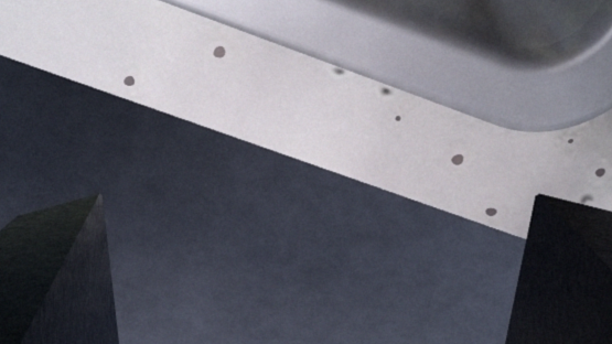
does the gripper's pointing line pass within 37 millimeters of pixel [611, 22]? no
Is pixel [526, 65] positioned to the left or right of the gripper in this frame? right
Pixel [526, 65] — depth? 154 millimeters
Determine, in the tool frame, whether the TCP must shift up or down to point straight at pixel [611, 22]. up
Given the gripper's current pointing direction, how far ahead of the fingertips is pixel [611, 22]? 85 millimeters
